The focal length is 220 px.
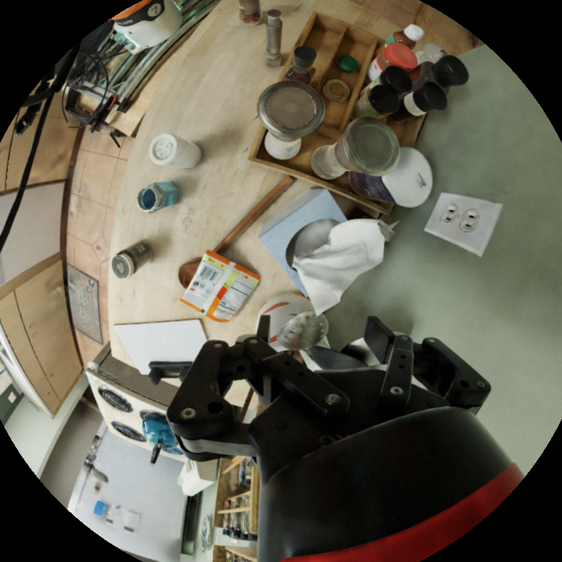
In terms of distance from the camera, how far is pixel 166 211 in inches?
14.76

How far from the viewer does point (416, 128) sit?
27.1cm

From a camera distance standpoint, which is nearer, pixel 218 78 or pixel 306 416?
pixel 306 416

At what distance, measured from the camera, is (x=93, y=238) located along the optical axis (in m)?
1.24

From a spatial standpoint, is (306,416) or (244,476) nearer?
(306,416)

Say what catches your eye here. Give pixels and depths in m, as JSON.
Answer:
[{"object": "pepper grinder", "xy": [323, 162], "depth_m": 0.294}, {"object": "slotted cooking utensil", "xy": [309, 330], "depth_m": 0.222}, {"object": "blue kettle", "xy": [162, 430], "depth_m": 0.609}, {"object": "seasoning container", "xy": [416, 105], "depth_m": 0.214}]

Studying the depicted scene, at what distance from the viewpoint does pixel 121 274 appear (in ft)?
1.10

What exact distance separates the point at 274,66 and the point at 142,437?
159.6cm

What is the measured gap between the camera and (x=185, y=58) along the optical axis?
0.767 feet

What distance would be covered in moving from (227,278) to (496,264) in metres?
0.42

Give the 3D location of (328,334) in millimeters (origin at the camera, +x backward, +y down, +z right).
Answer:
(-435, 111, 99)

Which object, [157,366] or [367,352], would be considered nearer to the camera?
[367,352]

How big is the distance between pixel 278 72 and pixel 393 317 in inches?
18.55

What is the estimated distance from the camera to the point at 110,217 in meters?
1.20

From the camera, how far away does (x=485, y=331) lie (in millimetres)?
136

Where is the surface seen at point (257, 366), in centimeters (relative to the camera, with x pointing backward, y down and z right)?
(-11.0, 4.6, -1.3)

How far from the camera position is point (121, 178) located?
1088mm

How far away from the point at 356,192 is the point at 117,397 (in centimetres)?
109.0
